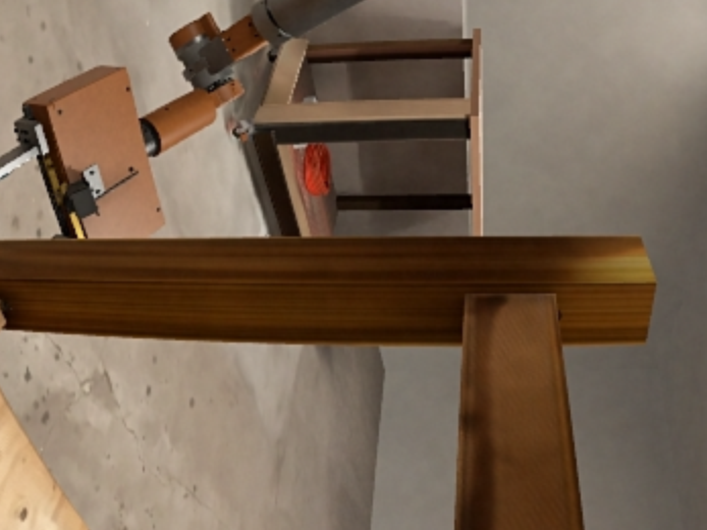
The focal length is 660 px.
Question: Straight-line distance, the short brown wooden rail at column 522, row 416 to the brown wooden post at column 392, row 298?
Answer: Roughly 0.105 meters.

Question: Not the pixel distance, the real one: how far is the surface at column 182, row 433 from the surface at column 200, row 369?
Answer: 0.226 meters or so.

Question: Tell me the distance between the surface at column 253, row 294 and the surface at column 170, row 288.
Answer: It comes to 0.050 meters.

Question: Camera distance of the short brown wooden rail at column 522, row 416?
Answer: Looks like 0.257 meters.

